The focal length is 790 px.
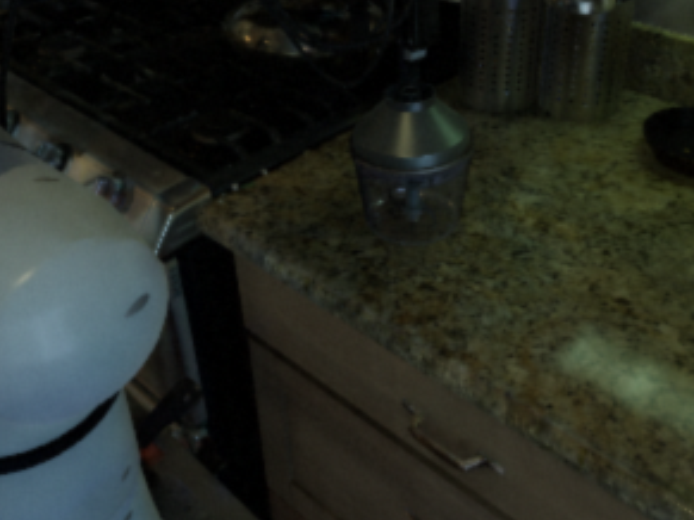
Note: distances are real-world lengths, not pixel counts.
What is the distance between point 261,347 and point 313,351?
0.121 metres

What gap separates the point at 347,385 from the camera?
3.057 ft

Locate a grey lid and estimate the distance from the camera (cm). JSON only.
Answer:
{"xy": [411, 137], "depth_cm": 80.4}

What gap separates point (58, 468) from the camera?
48.2 cm

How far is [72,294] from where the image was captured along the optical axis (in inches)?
13.98

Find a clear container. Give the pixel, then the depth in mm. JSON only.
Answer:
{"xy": [392, 201], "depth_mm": 839}

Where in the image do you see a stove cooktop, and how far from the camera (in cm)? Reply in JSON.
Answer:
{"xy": [351, 113], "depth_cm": 110.9}

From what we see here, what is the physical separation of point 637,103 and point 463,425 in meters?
0.606

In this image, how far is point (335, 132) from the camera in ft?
3.592

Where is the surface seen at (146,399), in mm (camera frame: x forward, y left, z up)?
(1239, 286, -197)

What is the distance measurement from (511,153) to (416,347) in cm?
37.7

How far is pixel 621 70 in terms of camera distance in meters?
1.053

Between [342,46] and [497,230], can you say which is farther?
[497,230]

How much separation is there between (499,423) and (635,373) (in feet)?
0.438

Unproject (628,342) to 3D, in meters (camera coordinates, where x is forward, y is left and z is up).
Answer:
(0.752, -0.271, -0.078)

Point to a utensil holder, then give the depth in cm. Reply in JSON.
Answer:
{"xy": [482, 3], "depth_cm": 103.3}

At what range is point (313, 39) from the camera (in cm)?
60.9

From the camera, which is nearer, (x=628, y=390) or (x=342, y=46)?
(x=342, y=46)

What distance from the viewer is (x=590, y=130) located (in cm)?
107.6

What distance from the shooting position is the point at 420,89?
2.767ft
